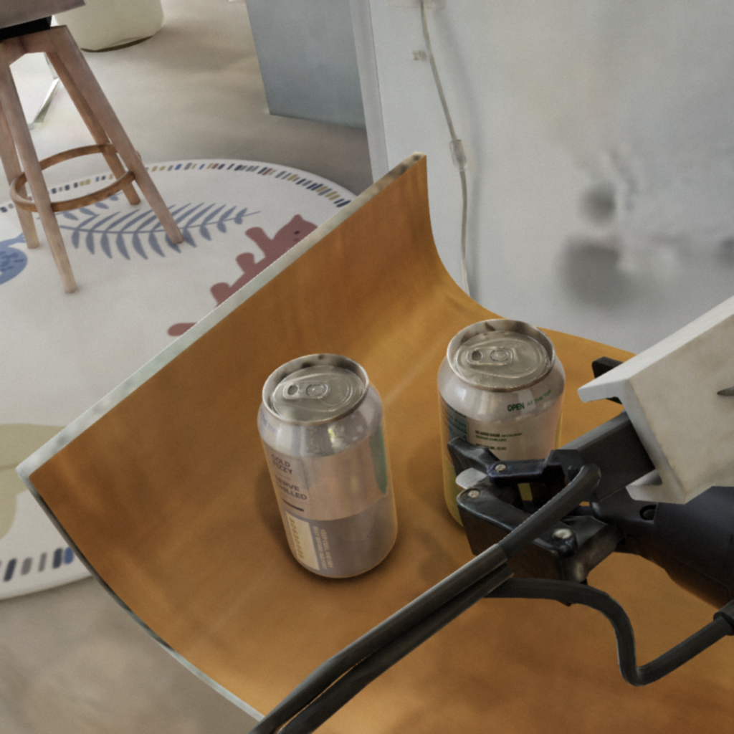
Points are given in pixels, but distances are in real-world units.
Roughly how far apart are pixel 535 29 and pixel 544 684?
629mm

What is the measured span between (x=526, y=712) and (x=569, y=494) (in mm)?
234

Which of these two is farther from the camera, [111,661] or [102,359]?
[102,359]

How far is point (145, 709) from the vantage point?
100.3 cm

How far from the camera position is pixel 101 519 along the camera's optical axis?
1.282ft

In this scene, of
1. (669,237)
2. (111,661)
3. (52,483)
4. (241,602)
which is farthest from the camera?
(111,661)

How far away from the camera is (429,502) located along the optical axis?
1.522 feet

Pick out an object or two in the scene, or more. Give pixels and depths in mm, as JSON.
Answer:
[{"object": "grey can", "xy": [332, 454], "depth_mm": 360}, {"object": "stool", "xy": [71, 69], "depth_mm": 1645}]

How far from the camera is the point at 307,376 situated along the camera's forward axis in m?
0.387

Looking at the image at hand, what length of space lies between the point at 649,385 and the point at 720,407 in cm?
2.0

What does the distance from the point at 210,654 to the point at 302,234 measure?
1553mm

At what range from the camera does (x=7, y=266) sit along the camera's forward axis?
1947mm

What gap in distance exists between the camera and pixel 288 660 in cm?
39.2

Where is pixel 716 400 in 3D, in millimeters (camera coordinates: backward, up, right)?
(-178, -8, 84)

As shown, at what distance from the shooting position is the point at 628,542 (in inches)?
10.80

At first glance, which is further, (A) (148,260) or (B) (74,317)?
(A) (148,260)

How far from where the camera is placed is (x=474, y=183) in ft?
2.954

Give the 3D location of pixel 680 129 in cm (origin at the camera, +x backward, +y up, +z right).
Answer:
(-72.6, 23.3, 30.7)
